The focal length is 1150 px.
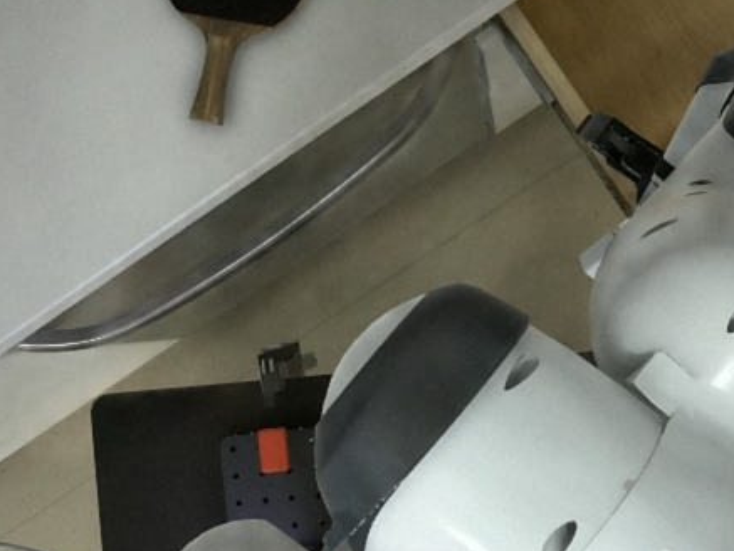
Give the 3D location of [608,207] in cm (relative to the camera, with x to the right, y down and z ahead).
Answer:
(40.6, -11.3, 192.8)

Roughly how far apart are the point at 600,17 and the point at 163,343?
0.92 meters

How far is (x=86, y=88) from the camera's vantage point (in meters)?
1.16

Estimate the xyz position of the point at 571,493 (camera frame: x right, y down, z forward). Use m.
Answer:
(0.072, 0.076, 0.399)

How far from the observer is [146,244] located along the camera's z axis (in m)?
1.14

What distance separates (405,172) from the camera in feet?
5.61

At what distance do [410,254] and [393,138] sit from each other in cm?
79.3

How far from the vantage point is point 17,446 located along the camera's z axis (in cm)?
191.3

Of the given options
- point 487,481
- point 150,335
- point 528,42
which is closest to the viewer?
point 487,481

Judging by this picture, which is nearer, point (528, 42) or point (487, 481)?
point (487, 481)

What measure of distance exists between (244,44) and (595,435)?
0.80m

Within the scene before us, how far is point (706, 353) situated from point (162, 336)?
1.38m

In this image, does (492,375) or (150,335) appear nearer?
(492,375)

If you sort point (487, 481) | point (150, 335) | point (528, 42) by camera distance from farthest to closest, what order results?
point (150, 335), point (528, 42), point (487, 481)

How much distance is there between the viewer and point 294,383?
1088mm

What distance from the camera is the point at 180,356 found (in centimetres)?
202.0

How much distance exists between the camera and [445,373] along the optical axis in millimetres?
409

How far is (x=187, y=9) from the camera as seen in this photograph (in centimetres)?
113.1

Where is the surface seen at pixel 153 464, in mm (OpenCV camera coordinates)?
(-204, 182, 1103)

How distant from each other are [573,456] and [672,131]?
89.6 cm

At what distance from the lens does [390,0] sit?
1117 millimetres

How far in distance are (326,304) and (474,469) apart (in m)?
1.59

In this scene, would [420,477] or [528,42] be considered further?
[528,42]
